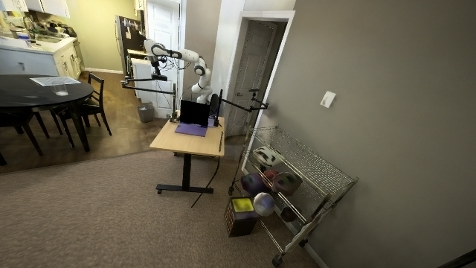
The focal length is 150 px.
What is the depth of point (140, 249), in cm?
133.2
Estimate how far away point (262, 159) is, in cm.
152.3
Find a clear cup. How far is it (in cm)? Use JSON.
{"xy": [59, 88], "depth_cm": 171.8}
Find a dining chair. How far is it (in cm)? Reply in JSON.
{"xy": [84, 106], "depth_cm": 210.4}
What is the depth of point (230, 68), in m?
2.40
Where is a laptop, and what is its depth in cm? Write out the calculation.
Position in the image: (191, 115)
Edges: (189, 134), (195, 102)
Span in pixels = sqrt((195 - 189)**2 + (134 - 102)**2) = 33 px
Real span ~ 38.1 cm
Distance = focal length * real span / span in pixels = 150 * 38.1 / 33 = 173.2 cm
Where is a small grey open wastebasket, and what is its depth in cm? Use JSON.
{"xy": [149, 115], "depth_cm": 301.4}
